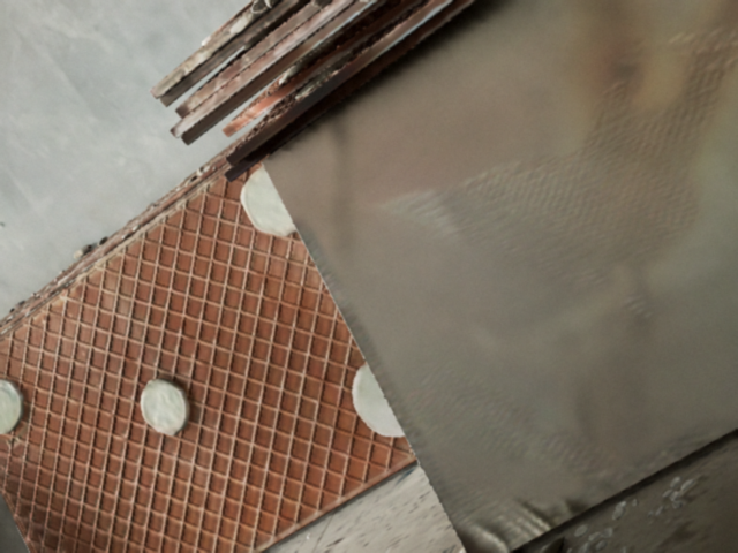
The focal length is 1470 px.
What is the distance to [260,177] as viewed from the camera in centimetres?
102.9

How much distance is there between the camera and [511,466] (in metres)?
0.738

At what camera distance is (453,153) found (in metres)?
0.749

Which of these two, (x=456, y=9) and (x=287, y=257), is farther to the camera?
(x=287, y=257)

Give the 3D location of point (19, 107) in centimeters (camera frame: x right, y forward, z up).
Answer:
(-27.9, 117.0, 13.5)

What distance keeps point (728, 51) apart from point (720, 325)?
128mm

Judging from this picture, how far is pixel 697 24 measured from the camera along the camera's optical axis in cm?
68.9

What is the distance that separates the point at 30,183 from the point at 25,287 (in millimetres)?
93

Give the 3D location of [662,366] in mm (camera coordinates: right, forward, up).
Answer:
(140, 701, -43)

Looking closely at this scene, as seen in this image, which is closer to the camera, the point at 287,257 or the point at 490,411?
the point at 490,411

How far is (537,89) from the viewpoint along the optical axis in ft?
2.385

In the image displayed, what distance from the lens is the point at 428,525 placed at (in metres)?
0.870

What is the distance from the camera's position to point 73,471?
1127 millimetres

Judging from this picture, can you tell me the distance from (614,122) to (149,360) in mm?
490

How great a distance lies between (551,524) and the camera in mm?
729

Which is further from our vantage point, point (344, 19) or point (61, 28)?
point (61, 28)

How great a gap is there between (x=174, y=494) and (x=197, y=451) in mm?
41
